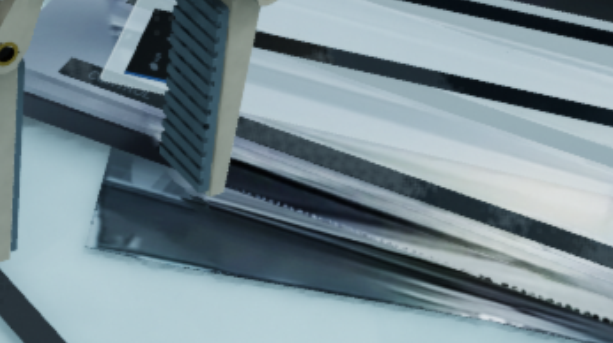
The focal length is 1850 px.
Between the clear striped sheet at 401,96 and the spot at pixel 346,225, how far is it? 58 millimetres
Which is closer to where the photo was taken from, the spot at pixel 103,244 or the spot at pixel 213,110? the spot at pixel 213,110
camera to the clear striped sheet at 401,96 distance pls 603 millimetres
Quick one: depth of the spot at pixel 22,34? 389 millimetres
